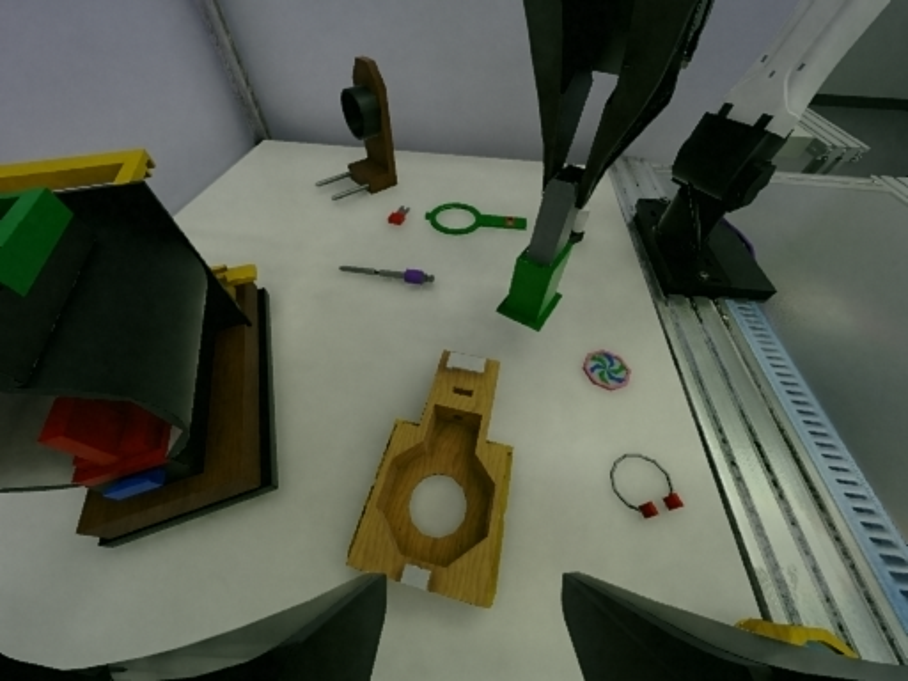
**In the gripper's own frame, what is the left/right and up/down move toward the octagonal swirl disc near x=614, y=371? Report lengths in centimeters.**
right 16.4 / down 3.1

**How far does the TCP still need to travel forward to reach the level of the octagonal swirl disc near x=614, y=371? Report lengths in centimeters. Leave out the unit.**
24.3

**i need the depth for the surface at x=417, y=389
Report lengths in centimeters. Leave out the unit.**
32.4

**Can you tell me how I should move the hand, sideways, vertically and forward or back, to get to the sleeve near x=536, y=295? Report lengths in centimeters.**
right 6.5 / up 5.4 / forward 20.0

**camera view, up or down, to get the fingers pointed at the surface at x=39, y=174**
up

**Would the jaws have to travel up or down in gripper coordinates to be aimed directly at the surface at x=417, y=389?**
down

